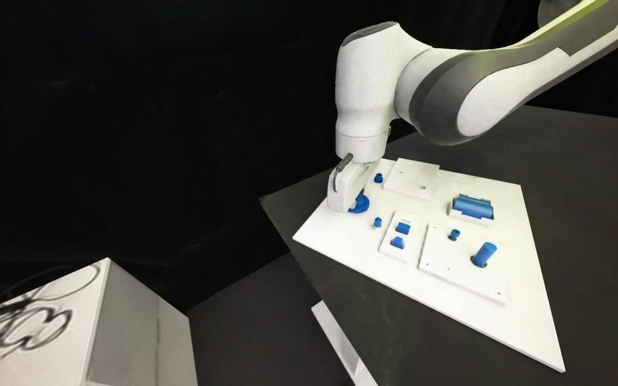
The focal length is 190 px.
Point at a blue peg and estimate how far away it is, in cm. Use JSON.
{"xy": [484, 253], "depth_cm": 29.1}
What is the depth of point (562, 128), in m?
0.656
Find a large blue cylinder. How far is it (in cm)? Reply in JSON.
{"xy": [478, 212], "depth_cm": 36.9}
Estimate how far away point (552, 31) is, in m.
0.185
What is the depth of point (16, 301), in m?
0.555
